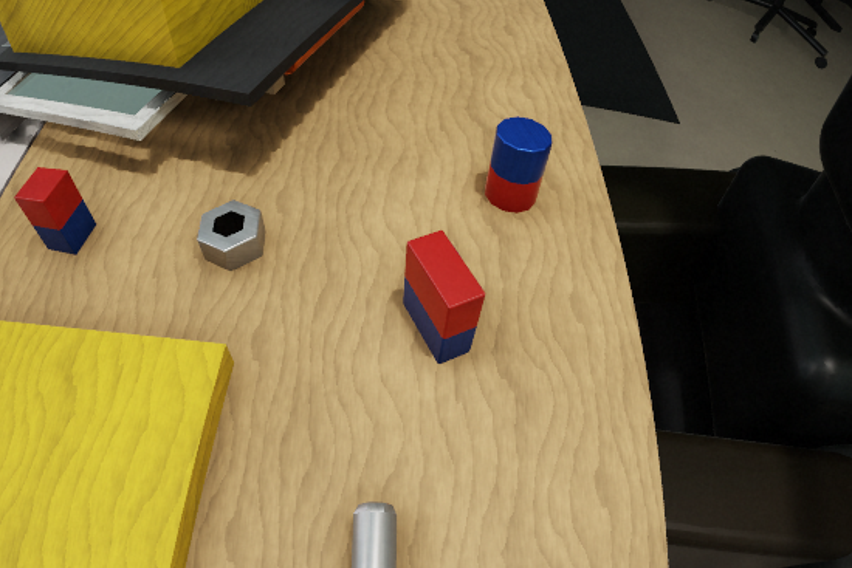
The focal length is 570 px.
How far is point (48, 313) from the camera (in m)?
0.190
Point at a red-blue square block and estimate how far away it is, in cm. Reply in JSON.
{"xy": [64, 232], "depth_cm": 19.1}
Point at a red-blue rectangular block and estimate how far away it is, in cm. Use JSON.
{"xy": [431, 290], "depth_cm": 15.6}
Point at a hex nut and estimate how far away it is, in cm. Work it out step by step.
Pixel: (243, 232)
Opposite edges: (201, 249), (263, 221)
Size in the image = √((263 − 201)² + (249 − 221)²) = 68 px
Physical size ≈ 2.4 cm
Depth = focal length × physical size / size in the image = 570 × 2.4 / 68 = 20.1 cm
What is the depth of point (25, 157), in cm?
23.6
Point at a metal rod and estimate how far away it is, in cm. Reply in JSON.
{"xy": [378, 545], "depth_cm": 14.0}
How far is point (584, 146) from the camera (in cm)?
22.6
